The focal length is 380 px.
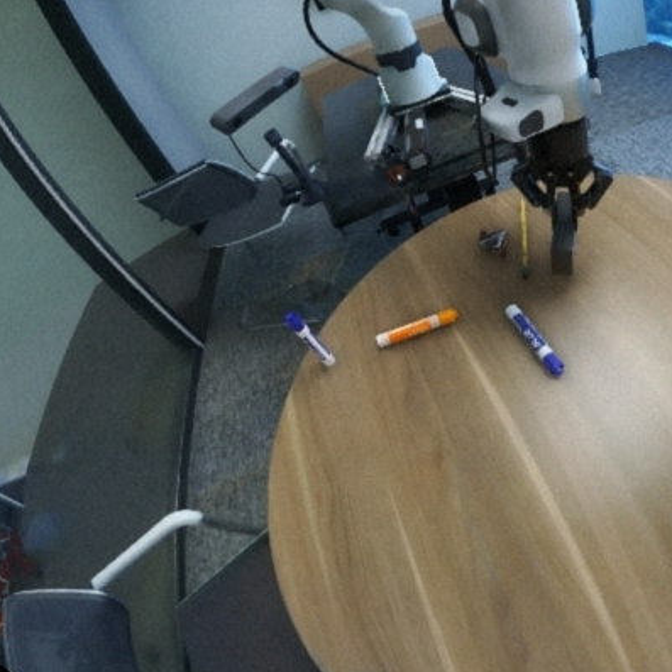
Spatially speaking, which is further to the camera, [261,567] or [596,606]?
[261,567]

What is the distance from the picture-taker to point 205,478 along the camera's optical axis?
1480 millimetres

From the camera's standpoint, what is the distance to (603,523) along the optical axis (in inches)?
11.25

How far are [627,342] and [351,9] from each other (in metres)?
0.835

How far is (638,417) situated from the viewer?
31.9cm

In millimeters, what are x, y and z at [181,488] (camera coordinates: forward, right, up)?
(1471, -672, -680)

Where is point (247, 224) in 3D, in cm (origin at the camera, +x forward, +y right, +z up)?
(157.2, -39.5, 47.9)

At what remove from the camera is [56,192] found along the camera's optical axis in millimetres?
1204

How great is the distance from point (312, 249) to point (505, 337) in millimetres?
1702

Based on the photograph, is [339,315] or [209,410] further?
[209,410]

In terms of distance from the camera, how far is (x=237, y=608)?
65.8 cm

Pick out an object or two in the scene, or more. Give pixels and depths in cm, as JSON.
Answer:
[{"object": "white board eraser", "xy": [564, 242], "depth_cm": 40.3}]

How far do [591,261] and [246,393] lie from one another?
58.11 inches

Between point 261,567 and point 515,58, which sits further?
point 261,567

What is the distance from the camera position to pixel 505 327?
18.49 inches

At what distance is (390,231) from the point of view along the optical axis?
176.0 centimetres

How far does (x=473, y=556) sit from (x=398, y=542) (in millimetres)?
85

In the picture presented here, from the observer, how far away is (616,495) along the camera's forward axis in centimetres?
29.3
